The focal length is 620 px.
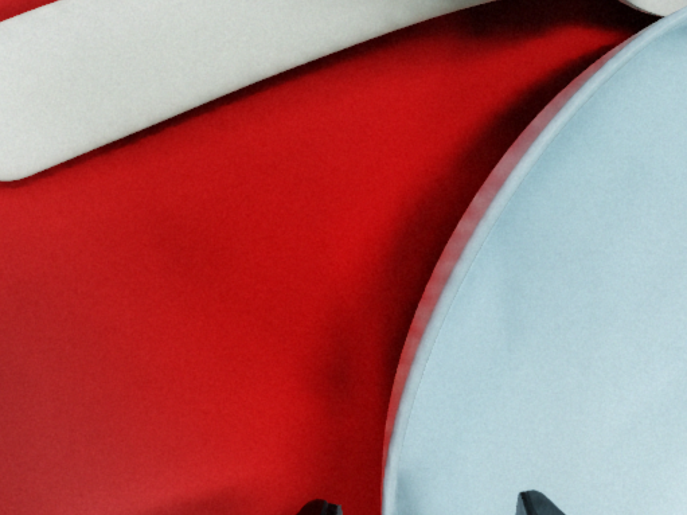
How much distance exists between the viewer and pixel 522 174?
83mm

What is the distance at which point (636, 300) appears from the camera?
12.6 centimetres

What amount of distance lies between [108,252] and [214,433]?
38 mm

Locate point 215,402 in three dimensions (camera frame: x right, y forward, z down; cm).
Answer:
(-2.3, 10.7, 2.6)

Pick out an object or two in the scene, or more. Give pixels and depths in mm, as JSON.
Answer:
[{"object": "white spoon", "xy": [176, 18], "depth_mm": 78}, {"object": "light blue plate", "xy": [585, 332], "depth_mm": 124}]

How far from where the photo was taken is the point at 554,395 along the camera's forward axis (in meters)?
0.127

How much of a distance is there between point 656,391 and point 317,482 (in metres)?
0.085

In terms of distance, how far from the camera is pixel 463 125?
0.104 meters

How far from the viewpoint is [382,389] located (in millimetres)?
117

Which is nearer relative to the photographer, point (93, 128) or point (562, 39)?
point (93, 128)

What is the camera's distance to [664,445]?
0.147 meters

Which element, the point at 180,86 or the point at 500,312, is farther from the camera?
the point at 500,312

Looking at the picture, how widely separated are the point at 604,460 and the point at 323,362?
0.080 m

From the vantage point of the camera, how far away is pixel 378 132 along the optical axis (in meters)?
0.100

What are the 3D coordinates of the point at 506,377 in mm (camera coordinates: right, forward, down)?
(32, 121, 24)

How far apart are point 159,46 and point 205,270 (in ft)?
0.121

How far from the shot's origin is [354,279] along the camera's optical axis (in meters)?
0.108
